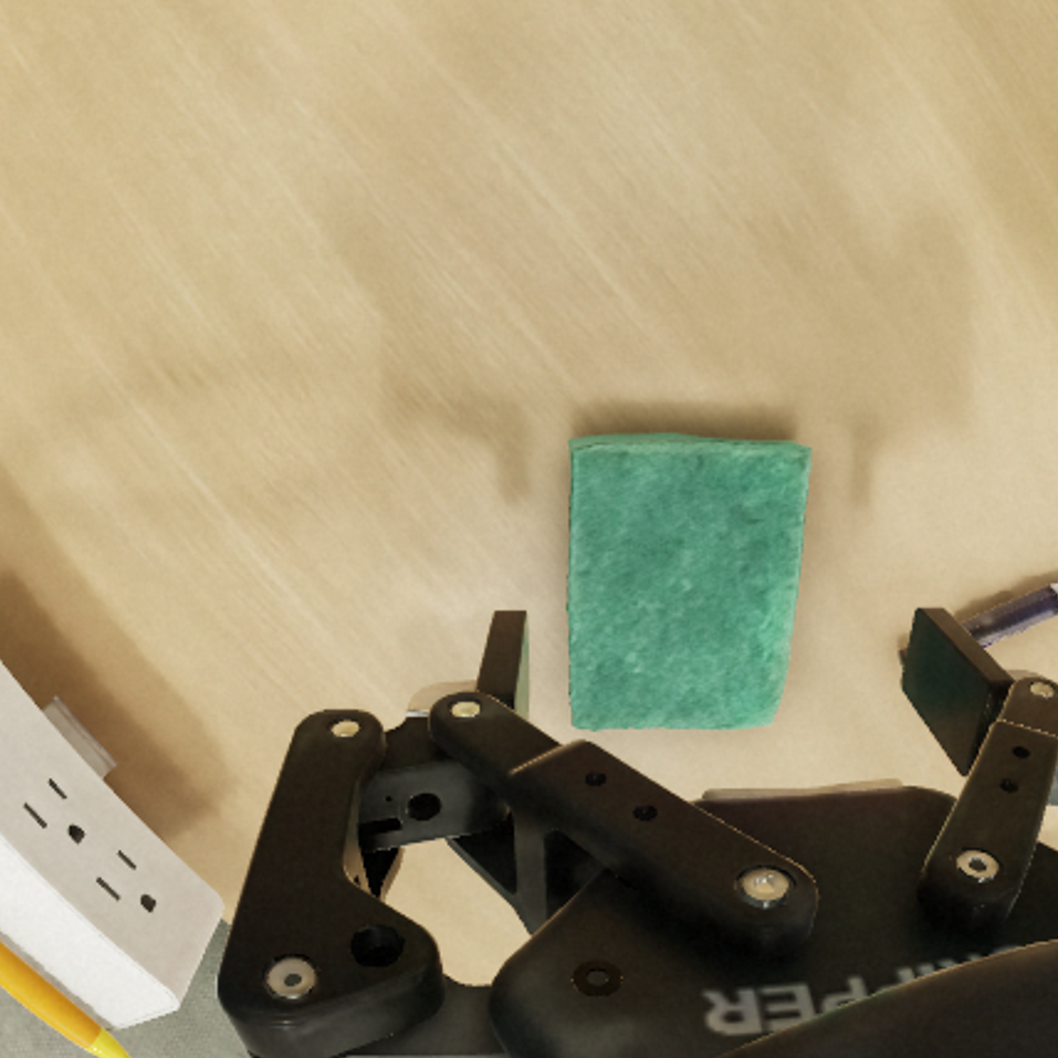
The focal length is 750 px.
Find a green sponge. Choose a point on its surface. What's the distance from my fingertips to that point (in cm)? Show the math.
Where the fingertips would meet: at (716, 622), depth ≈ 17.4 cm
Green sponge: at (710, 527), depth ≈ 19.1 cm
Ahead = object depth − fingertip depth = 19.1 − 17.4 = 1.7 cm
Right of the fingertips ≈ 0.1 cm
Down from the fingertips ≈ -2.3 cm
Total distance = √(ahead² + right² + down²) = √(1.7² + 0.1² + (-2.3)²) = 2.9 cm
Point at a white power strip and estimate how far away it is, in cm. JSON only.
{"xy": [102, 945], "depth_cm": 15.6}
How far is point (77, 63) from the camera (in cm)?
15.3
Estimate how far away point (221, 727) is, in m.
0.226
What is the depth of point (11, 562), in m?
0.204
